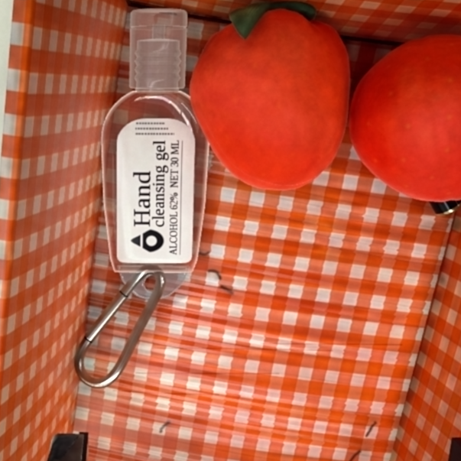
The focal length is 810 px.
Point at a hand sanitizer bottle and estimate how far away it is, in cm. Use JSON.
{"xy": [157, 131], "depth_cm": 26.8}
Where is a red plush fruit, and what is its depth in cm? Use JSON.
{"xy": [410, 135], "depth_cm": 23.2}
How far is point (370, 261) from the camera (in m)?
0.300
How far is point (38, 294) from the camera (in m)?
0.239
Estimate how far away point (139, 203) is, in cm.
27.7
